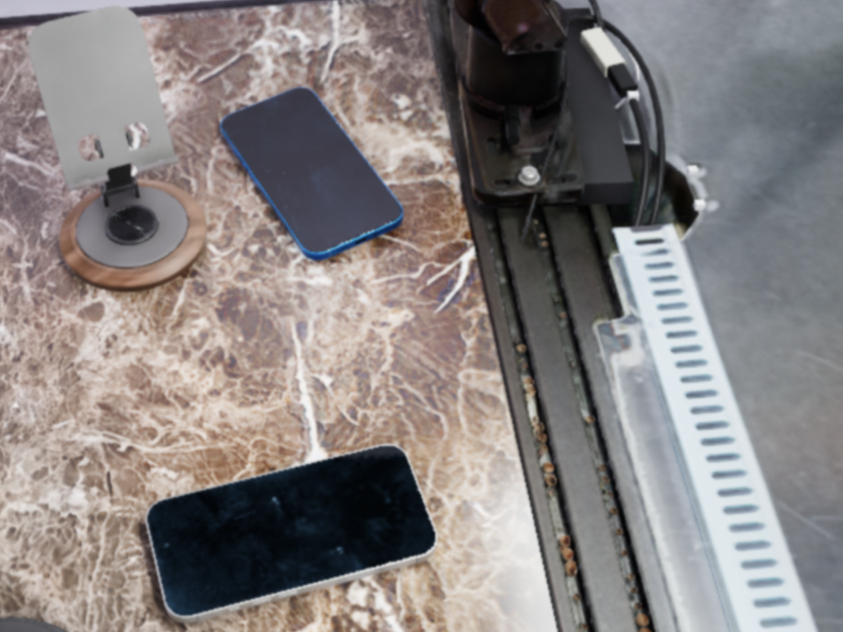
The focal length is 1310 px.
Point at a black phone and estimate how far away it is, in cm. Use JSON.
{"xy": [362, 521], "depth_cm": 69.7}
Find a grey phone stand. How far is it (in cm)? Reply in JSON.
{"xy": [99, 88], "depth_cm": 78.1}
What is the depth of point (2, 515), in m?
0.72
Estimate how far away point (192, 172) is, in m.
0.89
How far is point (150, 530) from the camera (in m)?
0.69
